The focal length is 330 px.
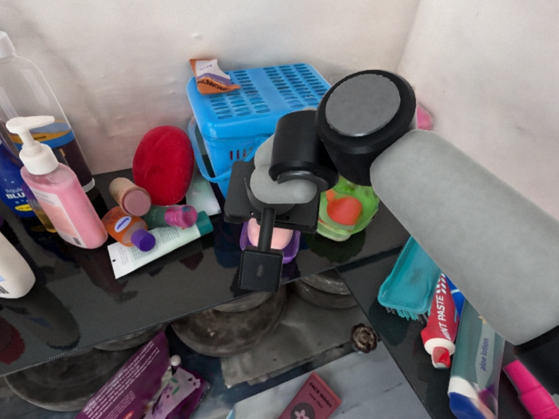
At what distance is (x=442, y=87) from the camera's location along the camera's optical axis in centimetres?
55.5

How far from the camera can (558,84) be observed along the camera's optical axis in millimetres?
401

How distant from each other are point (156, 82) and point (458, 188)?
45.4 centimetres

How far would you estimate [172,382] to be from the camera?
0.584 metres

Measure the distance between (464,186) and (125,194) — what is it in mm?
399

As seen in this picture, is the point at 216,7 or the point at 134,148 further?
the point at 134,148

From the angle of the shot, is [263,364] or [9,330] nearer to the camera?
[9,330]

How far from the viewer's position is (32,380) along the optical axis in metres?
0.544

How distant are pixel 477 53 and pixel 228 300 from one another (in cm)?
49.6

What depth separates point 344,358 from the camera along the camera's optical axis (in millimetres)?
644

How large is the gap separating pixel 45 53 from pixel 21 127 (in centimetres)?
14.6

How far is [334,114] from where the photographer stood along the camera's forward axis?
0.701ft

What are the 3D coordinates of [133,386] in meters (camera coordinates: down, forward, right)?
(0.286, 0.540, -0.236)

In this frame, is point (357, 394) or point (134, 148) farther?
point (357, 394)

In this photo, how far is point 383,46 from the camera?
59.4 cm

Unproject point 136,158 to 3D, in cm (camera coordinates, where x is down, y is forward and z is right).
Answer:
(-7.4, 48.6, -20.9)

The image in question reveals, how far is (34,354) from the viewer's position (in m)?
0.358
